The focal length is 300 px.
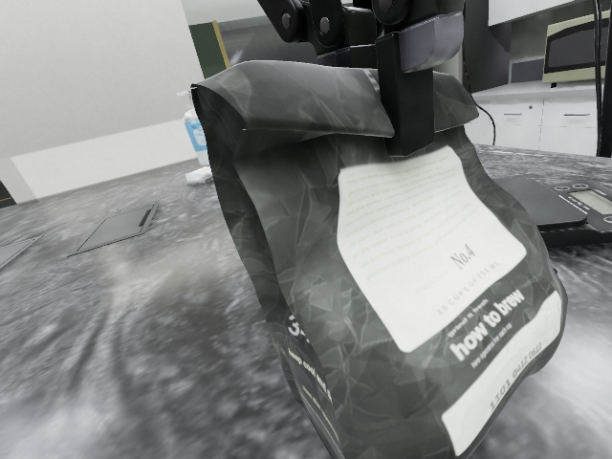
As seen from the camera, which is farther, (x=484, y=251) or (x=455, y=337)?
(x=484, y=251)

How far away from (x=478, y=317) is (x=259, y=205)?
0.093 metres

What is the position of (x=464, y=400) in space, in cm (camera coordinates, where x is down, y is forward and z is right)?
(5.9, 10.0, 5.5)

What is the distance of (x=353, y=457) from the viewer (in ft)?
0.308

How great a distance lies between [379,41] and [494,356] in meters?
0.117

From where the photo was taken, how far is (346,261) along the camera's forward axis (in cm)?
10.4

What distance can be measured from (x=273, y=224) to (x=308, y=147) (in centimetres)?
2.6

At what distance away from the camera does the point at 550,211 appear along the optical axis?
0.280 m

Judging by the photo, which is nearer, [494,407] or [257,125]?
[257,125]

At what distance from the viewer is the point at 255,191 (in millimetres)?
82

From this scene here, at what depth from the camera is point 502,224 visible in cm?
13.3

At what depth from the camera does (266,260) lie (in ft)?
0.372

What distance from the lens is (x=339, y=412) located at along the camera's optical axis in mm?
95

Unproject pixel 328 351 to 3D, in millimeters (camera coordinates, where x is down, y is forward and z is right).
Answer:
(39, 95, 7)

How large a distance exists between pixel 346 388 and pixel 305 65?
100 millimetres

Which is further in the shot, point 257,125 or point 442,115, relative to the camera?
point 442,115

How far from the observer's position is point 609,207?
290 mm
